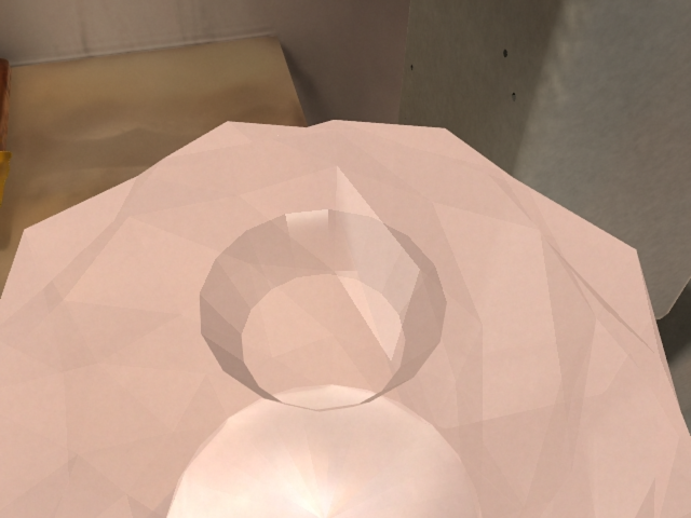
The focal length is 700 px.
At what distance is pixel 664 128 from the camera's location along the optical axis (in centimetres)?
34.2

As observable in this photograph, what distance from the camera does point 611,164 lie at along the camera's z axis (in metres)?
0.35

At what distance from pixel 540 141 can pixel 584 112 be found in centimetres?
2.3

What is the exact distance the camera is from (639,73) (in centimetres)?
31.0

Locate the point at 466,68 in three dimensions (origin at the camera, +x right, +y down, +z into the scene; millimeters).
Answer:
(67, -104, 385)

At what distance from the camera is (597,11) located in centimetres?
27.8

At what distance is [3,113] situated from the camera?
65.6 centimetres

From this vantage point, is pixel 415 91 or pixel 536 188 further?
pixel 415 91

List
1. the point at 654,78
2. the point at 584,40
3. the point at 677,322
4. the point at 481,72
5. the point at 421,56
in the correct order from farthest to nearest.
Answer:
the point at 677,322 > the point at 421,56 > the point at 481,72 > the point at 654,78 > the point at 584,40

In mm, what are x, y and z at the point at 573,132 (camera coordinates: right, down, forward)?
(107, -59, 328)

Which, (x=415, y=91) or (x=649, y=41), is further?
(x=415, y=91)

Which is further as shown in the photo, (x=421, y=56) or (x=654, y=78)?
(x=421, y=56)

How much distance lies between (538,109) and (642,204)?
10.9 centimetres

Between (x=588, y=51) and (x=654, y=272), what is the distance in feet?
0.67

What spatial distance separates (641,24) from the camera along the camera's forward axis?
0.29 meters

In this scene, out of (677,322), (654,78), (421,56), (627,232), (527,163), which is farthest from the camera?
(677,322)

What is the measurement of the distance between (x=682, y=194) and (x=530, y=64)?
138 mm

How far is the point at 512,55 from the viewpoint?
0.33 metres

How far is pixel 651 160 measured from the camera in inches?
14.10

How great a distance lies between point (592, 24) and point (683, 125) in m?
0.10

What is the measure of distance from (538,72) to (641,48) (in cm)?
4.3

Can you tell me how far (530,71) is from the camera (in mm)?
315

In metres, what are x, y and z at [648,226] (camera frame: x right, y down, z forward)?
(0.174, -0.019, 0.403)
